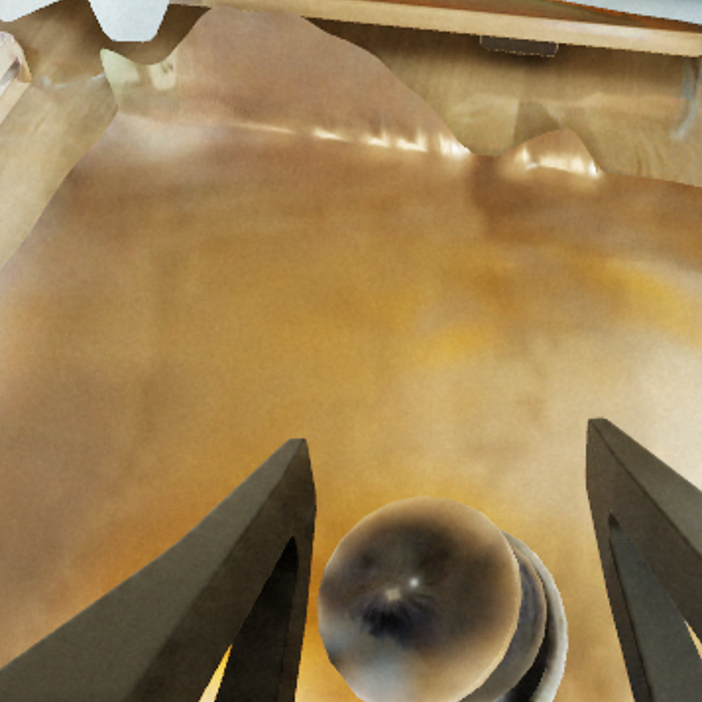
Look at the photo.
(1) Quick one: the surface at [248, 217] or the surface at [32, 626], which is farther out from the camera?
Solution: surface at [248, 217]
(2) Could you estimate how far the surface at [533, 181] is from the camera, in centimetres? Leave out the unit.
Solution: 30.1
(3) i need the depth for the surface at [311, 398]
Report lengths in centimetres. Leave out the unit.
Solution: 28.1
